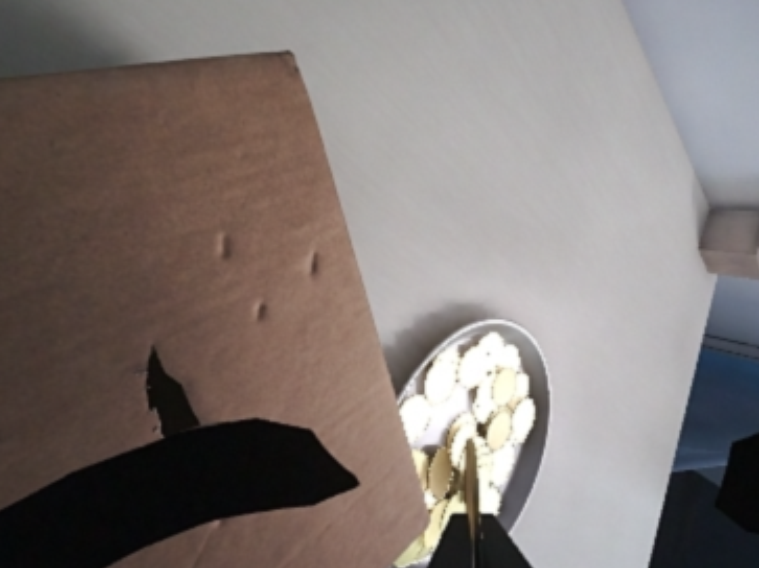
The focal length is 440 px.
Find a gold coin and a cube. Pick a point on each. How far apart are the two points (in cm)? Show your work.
Gold coin: at (467, 376), depth ≈ 34.3 cm
Cube: at (724, 230), depth ≈ 70.1 cm
Gap across the image ≈ 44.3 cm
Depth gap = 70.1 - 34.3 = 35.8 cm
Total distance = √(gap across the image² + depth gap²) = √(44.3² + 35.8²) = 57.0 cm
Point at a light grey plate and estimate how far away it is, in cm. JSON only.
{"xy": [532, 358], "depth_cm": 39.3}
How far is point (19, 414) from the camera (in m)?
0.10
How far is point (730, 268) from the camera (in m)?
0.71
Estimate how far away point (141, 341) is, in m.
0.11
